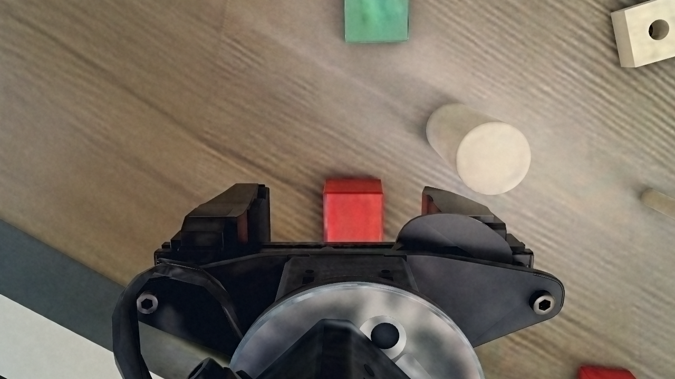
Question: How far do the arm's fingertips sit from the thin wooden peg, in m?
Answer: About 0.192 metres straight-line.

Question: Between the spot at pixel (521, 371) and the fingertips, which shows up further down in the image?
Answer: In the image, the spot at pixel (521, 371) appears further down.

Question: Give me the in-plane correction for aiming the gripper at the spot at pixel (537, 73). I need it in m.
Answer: Move the gripper 0.104 metres right and 0.050 metres up.

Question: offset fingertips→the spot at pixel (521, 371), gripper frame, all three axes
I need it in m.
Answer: Estimate: 0.109 metres right, 0.127 metres down and 0.119 metres forward.

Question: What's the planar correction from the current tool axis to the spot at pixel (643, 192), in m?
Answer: Aligning the claw with the spot at pixel (643, 192) in the gripper frame takes 0.167 metres right and 0.015 metres down.

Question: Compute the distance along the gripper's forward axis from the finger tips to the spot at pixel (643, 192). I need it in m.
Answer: About 0.114 metres, forward only.

